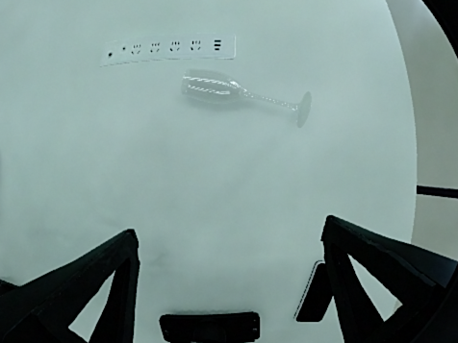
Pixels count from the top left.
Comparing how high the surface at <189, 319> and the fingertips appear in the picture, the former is lower.
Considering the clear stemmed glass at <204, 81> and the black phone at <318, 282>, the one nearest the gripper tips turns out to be the clear stemmed glass.
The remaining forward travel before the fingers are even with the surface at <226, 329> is 99 mm.
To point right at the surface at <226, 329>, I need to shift 2 mm left and 367 mm down.
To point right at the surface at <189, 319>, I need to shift 73 mm left and 344 mm down.
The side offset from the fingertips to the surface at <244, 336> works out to 35 mm right.
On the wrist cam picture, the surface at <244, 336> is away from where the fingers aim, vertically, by 390 mm down.
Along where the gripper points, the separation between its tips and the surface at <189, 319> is 111 mm.
